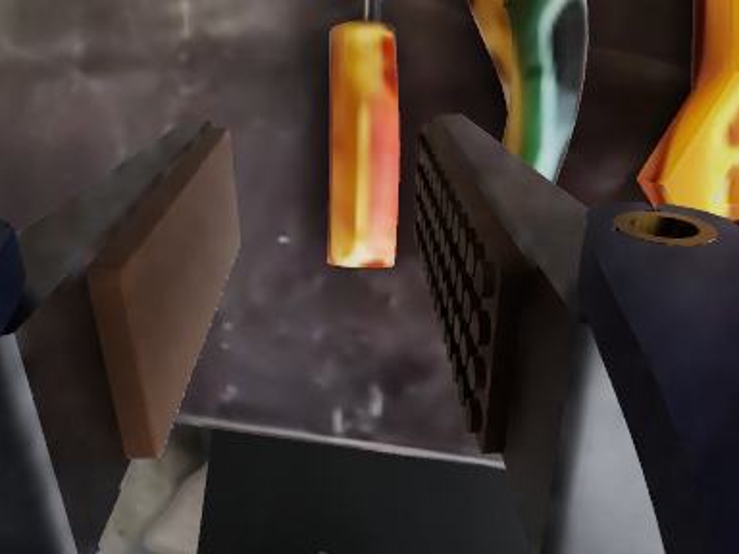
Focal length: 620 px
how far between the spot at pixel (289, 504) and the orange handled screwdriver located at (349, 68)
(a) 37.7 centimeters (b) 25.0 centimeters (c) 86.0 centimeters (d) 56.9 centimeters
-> (d) 56.9 centimeters
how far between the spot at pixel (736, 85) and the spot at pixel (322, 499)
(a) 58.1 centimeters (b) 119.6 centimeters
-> (a) 58.1 centimeters
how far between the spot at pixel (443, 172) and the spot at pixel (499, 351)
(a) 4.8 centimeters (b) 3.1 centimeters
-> (b) 3.1 centimeters
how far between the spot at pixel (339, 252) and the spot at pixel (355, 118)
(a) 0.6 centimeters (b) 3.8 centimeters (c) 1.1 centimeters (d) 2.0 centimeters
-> (b) 3.8 centimeters
